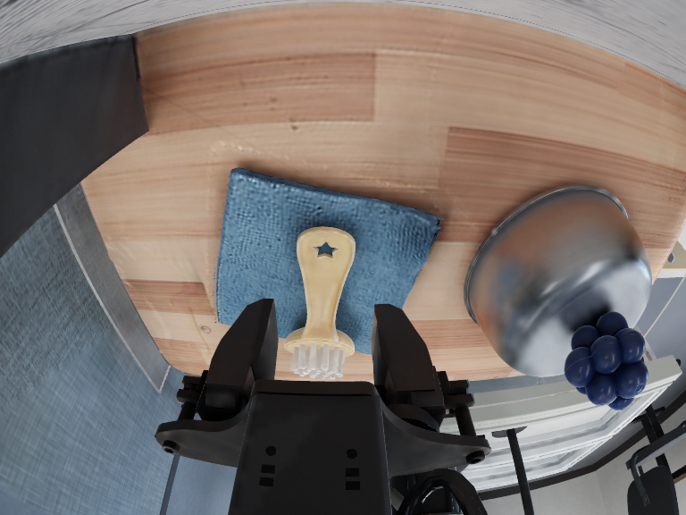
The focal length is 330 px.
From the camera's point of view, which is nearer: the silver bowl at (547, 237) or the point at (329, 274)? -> The silver bowl at (547, 237)
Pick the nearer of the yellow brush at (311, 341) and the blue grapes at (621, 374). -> The blue grapes
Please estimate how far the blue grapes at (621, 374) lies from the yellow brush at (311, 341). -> 15.4 centimetres
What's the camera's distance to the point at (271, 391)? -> 6.6 centimetres
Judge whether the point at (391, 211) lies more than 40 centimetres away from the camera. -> No
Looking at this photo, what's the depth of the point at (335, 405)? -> 6.4 centimetres
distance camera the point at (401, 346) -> 10.8 centimetres
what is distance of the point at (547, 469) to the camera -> 55.7 centimetres
